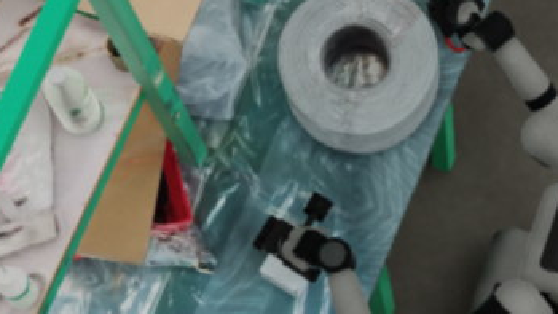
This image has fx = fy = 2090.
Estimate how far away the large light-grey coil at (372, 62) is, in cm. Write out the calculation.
True size ≈ 30.9 cm
Endpoints: (277, 62), (438, 62)
Size in the image = 438 − 277 = 161 px
Depth = focal length × true size / size in the image = 2090 × 30.9 / 161 = 401.1 cm
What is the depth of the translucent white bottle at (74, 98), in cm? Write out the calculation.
True size ≈ 7.0 cm
Endpoints: (54, 111), (90, 90)
Size in the image = √((90 − 54)² + (111 − 90)²) = 42 px
Depth = focal length × true size / size in the image = 2090 × 7.0 / 42 = 348.3 cm
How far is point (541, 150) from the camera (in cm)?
369.1
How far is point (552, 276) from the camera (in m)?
3.566
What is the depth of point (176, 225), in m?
4.013
